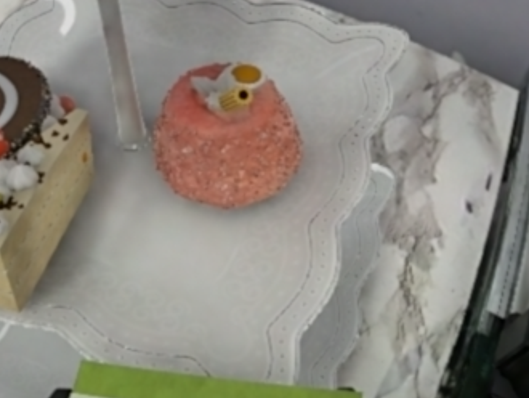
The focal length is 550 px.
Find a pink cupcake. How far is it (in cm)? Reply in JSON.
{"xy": [215, 137], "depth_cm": 18.5}
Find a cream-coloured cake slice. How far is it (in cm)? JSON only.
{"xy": [2, 268], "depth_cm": 15.6}
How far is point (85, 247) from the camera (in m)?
0.20
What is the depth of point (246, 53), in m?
0.25
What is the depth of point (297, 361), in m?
0.16
